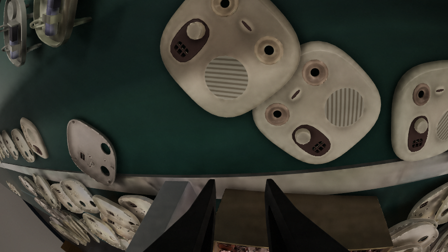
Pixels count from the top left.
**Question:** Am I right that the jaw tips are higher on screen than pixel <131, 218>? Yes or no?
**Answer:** Yes.

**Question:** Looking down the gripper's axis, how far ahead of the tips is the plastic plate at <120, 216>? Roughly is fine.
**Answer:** 5 inches from the fingertips.

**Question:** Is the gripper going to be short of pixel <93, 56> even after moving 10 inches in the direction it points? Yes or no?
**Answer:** no

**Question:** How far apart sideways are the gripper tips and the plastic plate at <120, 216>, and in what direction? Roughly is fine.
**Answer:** Roughly 9 inches left for the plastic plate at <120, 216>.

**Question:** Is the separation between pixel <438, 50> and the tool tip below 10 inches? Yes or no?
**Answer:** yes

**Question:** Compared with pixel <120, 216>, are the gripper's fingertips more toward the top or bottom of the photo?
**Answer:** The gripper's fingertips are closer to the top edge than pixel <120, 216>.

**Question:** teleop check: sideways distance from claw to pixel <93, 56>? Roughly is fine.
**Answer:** Around 7 inches left.

